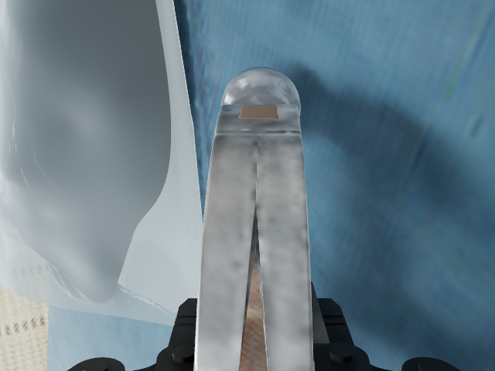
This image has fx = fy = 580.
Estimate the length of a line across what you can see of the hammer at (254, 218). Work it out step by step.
Real size ≈ 2.1 cm
Endpoints: (203, 218), (307, 218)
Size in pixels = 307 - 203 = 104 px
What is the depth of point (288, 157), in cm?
12.3
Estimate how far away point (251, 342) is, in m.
0.150
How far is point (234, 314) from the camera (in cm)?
10.8
